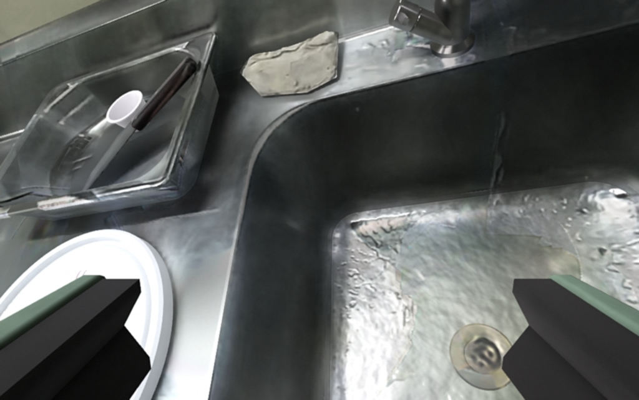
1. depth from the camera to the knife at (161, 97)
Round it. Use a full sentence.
The range from the camera to the knife at (161, 97) is 43 cm.
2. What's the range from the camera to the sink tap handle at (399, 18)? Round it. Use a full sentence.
The sink tap handle at (399, 18) sits 34 cm from the camera.
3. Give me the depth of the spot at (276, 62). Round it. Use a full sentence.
The spot at (276, 62) is at a depth of 46 cm.
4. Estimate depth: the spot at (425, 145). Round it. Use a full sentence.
The spot at (425, 145) has a depth from the camera of 48 cm.
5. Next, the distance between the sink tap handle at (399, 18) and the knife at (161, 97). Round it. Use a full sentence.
The knife at (161, 97) lies at a distance from the sink tap handle at (399, 18) of about 31 cm.
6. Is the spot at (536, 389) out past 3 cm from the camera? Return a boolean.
true
